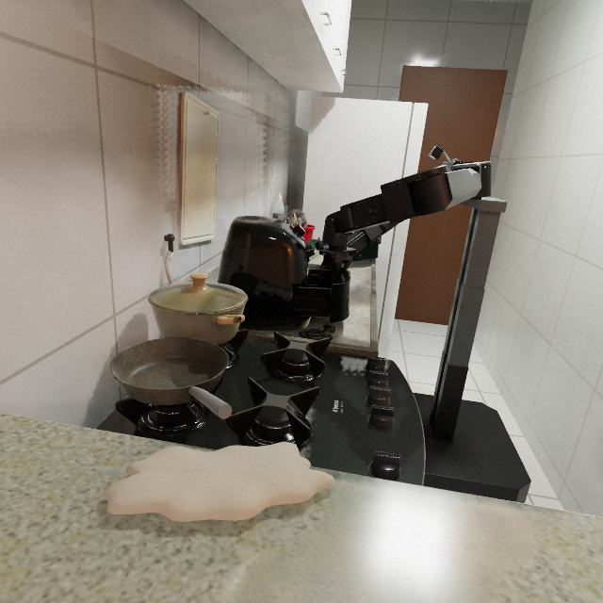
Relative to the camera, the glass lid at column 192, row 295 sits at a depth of 35.7 inches.
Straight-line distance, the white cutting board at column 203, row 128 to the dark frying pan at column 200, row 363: 27.7 inches.
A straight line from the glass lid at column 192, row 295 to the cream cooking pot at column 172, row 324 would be 3.0 inches long.
